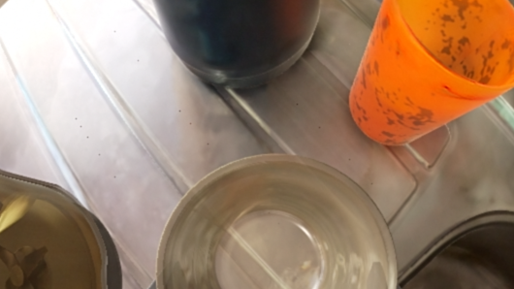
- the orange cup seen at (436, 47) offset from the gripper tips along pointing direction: 15cm.
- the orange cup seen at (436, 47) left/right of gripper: Right.
